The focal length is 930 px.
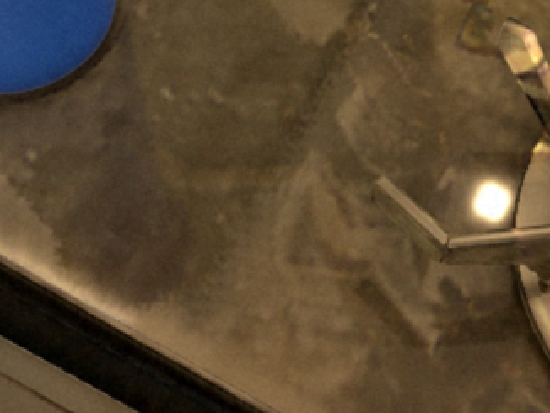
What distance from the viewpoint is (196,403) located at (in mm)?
460

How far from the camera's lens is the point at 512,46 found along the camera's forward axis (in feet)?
0.808

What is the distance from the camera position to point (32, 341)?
0.584m

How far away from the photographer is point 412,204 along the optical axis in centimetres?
22.3

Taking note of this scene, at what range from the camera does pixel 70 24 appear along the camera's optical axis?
0.267 meters

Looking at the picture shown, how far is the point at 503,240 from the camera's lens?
0.218 metres

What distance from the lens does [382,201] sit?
8.99 inches

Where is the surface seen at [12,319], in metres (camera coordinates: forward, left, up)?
(0.540, 0.149, -0.064)

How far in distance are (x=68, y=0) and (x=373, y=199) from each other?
10.4 cm

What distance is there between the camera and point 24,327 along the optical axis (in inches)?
21.51

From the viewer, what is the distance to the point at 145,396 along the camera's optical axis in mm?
538

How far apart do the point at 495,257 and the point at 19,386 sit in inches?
6.27

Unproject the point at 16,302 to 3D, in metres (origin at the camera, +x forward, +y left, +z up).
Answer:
(0.473, 0.129, -0.048)

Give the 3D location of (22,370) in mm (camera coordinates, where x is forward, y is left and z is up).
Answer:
(304, 80, -52)
